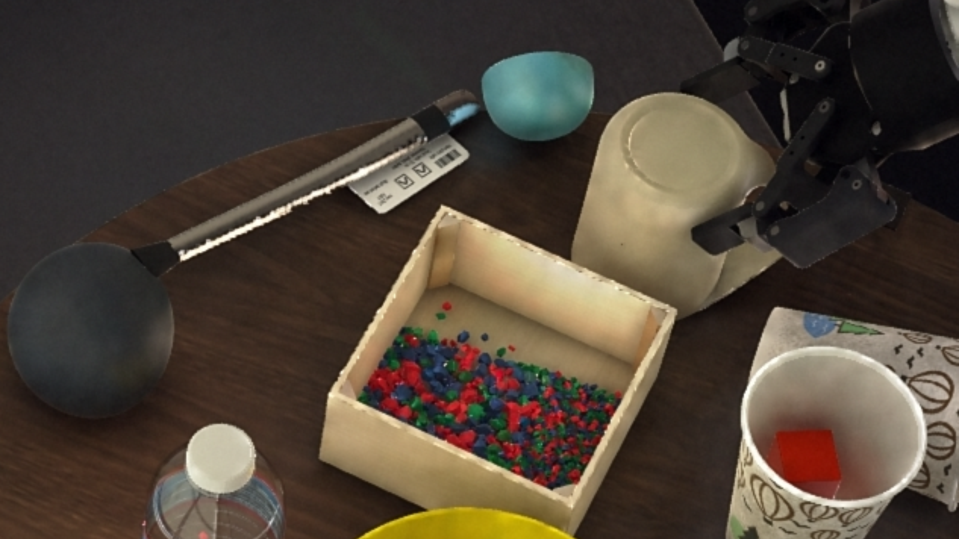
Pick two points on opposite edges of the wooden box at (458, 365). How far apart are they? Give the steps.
Real size ≈ 13.8 cm
Opposite edges: (369, 324), (622, 442)
Size in the image = √((622 − 369)² + (442 − 324)²) = 279 px
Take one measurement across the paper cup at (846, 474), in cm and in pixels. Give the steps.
Real size ≈ 8.3 cm
Opposite edges: (737, 462), (908, 482)
Size in the image = √((908 − 737)² + (482 − 462)²) = 172 px
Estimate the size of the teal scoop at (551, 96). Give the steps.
Real size ≈ 5.9 cm
Opposite edges: (483, 96), (593, 96)
Size in the image = 593 − 483 = 110 px
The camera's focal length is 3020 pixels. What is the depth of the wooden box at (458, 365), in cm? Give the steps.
Distance = focal length × real size ÷ size in the image = 3020 × 13.8 ÷ 279 = 149.4 cm
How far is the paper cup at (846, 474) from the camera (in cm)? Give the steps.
Distance = focal length × real size ÷ size in the image = 3020 × 8.3 ÷ 172 = 145.7 cm
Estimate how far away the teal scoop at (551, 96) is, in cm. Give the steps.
Distance = focal length × real size ÷ size in the image = 3020 × 5.9 ÷ 110 = 162.0 cm
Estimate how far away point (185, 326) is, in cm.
155.8
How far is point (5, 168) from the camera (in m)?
2.388
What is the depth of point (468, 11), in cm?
252.2
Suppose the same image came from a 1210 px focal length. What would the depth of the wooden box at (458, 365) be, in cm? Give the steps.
Distance = focal length × real size ÷ size in the image = 1210 × 13.8 ÷ 279 = 59.8 cm
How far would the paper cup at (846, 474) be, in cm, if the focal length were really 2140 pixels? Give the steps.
Distance = focal length × real size ÷ size in the image = 2140 × 8.3 ÷ 172 = 103.3 cm
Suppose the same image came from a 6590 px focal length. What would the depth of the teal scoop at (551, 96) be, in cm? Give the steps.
Distance = focal length × real size ÷ size in the image = 6590 × 5.9 ÷ 110 = 353.5 cm
